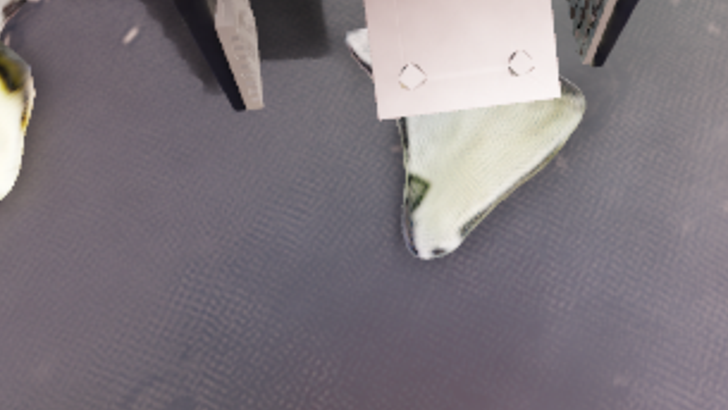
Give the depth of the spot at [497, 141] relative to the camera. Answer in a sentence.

That's 25.1 centimetres.

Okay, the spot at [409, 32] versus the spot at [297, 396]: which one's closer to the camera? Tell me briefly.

Going with the spot at [409, 32].

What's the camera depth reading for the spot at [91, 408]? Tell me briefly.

Roughly 23.3 centimetres.

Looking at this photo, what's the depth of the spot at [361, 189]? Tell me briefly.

About 25.4 centimetres.

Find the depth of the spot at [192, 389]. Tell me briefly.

Around 23.3 centimetres.

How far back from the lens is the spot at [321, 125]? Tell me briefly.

About 26.4 centimetres.

